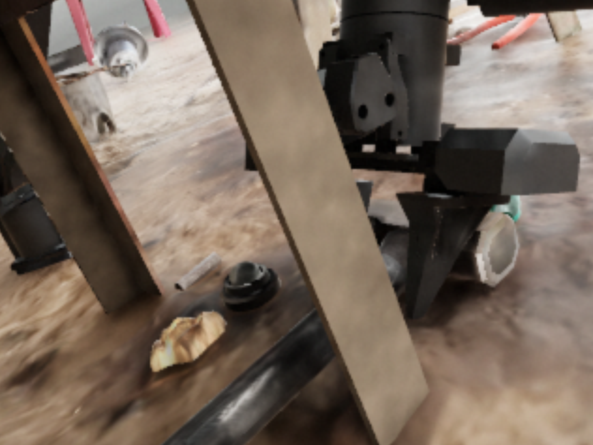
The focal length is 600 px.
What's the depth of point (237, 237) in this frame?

About 51.6 cm.

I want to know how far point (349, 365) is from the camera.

About 23.8 cm.

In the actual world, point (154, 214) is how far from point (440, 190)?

About 41.5 cm.

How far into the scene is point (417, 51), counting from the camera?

About 30.0 cm.

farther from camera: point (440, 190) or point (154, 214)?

Point (154, 214).

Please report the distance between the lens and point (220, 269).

About 46.5 cm.

